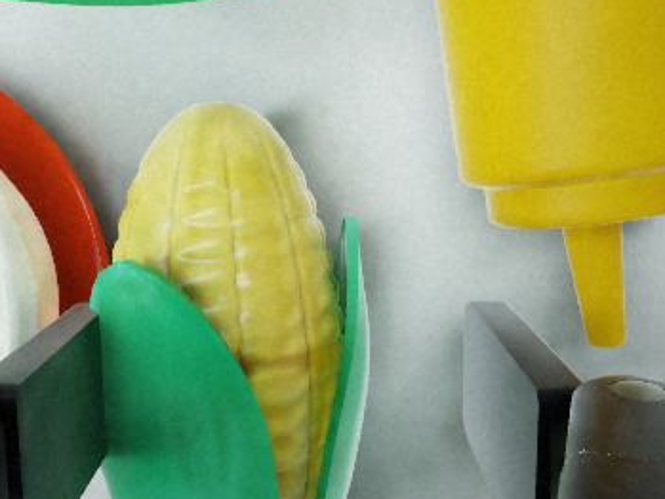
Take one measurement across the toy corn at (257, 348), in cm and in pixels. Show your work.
Physical size ≈ 3.9 cm
Opposite edges: (103, 360), (369, 341)
Size in pixels = √((369 − 103)² + (360 − 341)²) = 267 px
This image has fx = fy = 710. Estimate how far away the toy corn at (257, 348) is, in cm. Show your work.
Depth = focal length × physical size ÷ size in pixels = 710 × 3.9 ÷ 267 = 10.4 cm
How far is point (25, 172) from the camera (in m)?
0.137
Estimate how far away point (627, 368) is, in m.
0.121
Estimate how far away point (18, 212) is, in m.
0.115
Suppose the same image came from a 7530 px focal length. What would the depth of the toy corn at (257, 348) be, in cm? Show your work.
Depth = focal length × physical size ÷ size in pixels = 7530 × 3.9 ÷ 267 = 110.0 cm
